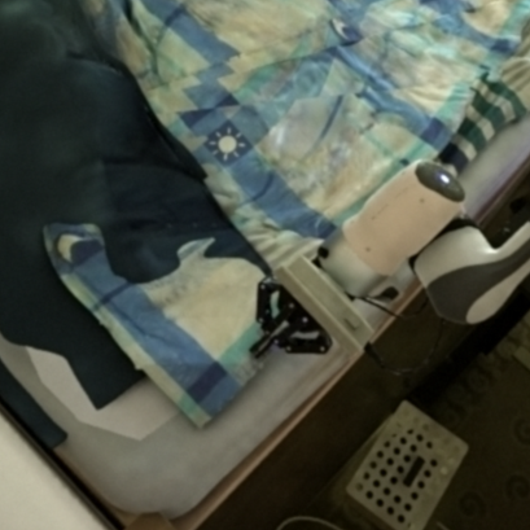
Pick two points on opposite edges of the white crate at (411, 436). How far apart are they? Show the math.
True span ≈ 32.1 cm
Opposite edges: (374, 524), (439, 424)
Apparent span = √((439 − 374)² + (524 − 424)²) = 119 px
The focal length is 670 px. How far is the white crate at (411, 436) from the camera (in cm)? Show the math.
Distance from the camera = focal length × true span / apparent span = 670 × 32.1 / 119 = 180.7 cm
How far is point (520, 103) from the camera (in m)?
1.27
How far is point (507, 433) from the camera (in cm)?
208.0
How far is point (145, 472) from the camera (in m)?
0.87
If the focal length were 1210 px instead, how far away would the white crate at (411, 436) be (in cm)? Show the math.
Distance from the camera = focal length × true span / apparent span = 1210 × 32.1 / 119 = 326.4 cm
